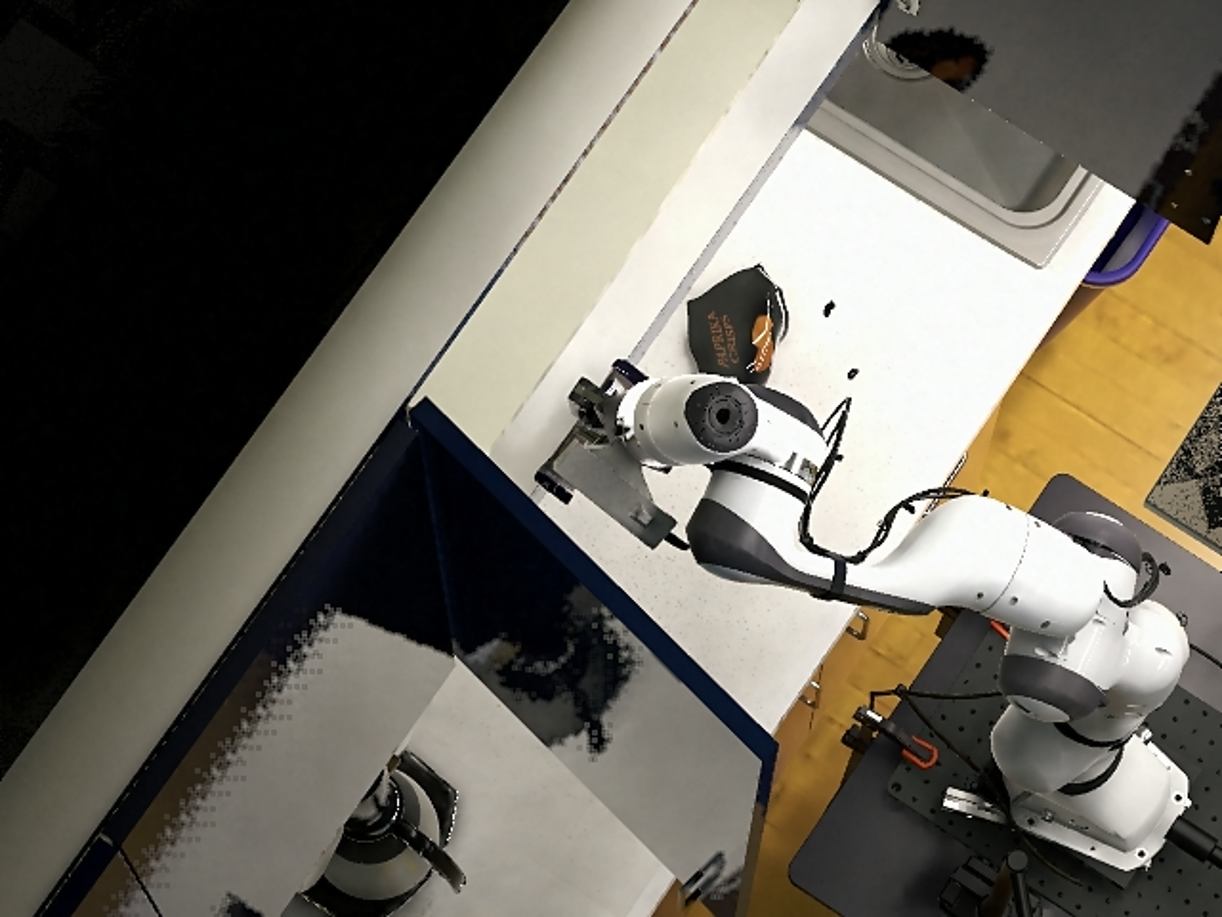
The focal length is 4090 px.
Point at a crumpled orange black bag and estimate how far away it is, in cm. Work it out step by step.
Position in the image: (737, 337)
Edge pixels: (691, 351), (788, 313)
Size in the image = sqrt((788 - 691)^2 + (351 - 313)^2) = 104 px
True size ≈ 12.8 cm
Distance from the camera = focal length * true size / size in the image = 4090 * 12.8 / 104 = 503.4 cm
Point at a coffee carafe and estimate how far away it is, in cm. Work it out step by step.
Position in the image: (388, 874)
Edge pixels: (369, 899), (436, 819)
Size in the image = sqrt((436 - 369)^2 + (899 - 819)^2) = 104 px
True size ≈ 12.5 cm
Distance from the camera = focal length * true size / size in the image = 4090 * 12.5 / 104 = 491.6 cm
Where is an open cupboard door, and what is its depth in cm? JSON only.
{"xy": [697, 770], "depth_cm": 367.9}
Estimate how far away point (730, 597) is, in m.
4.898
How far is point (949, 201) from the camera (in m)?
5.038
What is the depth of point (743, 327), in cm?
492.6
